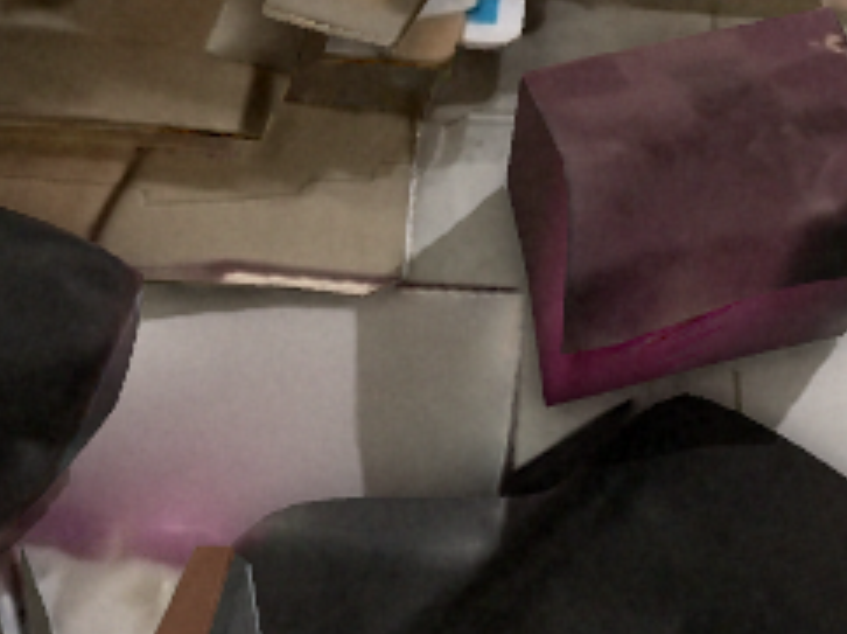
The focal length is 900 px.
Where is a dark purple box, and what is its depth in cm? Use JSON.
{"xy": [733, 229], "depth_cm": 32.1}
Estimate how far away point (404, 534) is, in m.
0.339
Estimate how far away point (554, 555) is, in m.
0.339
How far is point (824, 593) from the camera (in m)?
0.333
